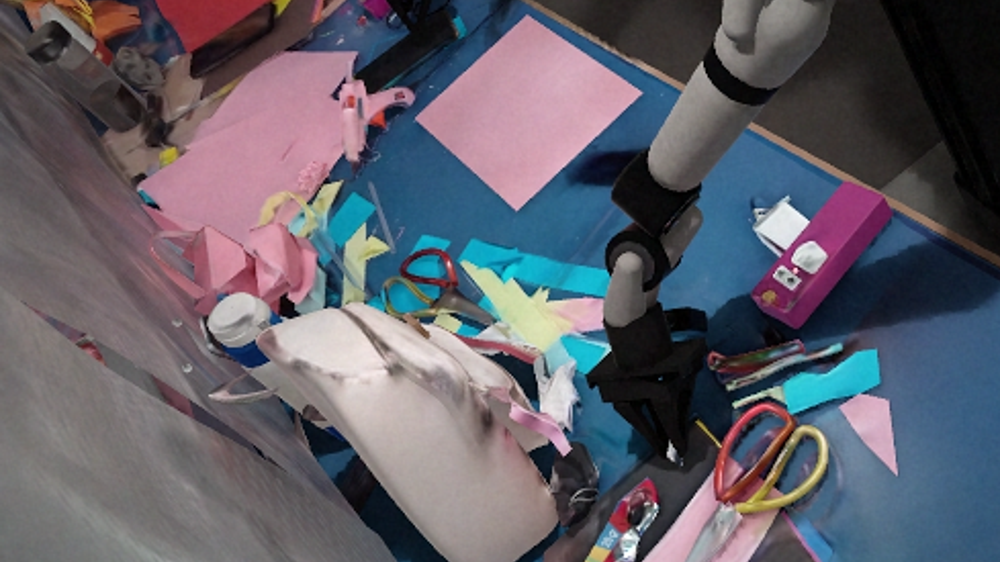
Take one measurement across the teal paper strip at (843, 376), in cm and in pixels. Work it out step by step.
Real size ~ 9.1 cm
Opposite edges: (785, 395), (878, 366)
Size in the image = sqrt((878 - 785)**2 + (395 - 366)**2) = 97 px
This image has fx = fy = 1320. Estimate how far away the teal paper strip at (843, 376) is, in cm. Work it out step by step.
Depth = focal length * real size / size in the image = 1320 * 9.1 / 97 = 123.8 cm
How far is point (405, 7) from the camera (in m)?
1.868
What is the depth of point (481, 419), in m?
1.207
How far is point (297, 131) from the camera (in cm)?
188.6
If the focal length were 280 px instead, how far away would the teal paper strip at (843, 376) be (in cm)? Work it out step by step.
Depth = focal length * real size / size in the image = 280 * 9.1 / 97 = 26.3 cm
